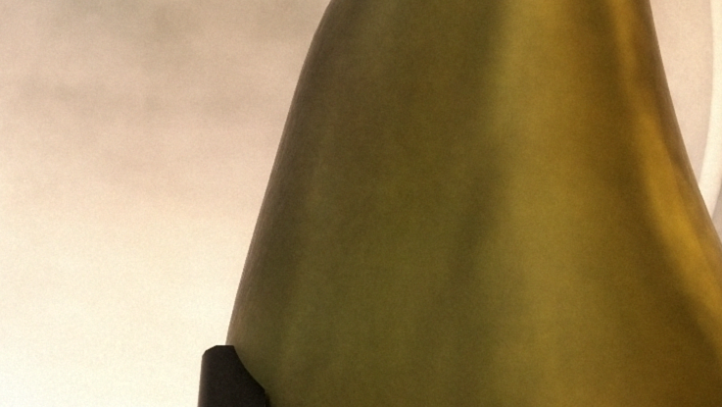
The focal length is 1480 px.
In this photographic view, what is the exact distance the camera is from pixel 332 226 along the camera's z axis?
150 mm

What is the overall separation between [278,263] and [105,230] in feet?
0.343

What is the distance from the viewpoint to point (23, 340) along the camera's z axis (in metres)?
0.258

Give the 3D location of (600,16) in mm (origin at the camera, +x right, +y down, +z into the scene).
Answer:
(24, -19, 150)

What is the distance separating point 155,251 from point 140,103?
0.026 m

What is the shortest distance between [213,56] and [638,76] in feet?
0.360

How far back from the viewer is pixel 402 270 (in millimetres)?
143

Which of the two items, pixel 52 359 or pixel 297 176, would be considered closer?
pixel 297 176

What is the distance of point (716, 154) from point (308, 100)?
0.102 meters

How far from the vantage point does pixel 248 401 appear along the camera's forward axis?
0.147 meters

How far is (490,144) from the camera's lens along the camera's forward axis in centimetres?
14.5

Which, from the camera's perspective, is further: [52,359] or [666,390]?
[52,359]

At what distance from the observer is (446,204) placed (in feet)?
0.472

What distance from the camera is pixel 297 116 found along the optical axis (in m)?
0.163

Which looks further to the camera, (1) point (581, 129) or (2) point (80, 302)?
(2) point (80, 302)

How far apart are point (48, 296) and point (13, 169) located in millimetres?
24

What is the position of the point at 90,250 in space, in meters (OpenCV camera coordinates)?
(-0.047, 0.008, 0.254)

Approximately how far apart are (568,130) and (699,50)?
101 millimetres

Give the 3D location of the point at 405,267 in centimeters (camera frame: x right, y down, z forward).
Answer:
(0.4, 0.6, 14.3)

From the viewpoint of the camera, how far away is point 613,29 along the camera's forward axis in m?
0.150

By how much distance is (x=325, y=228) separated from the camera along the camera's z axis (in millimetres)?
150
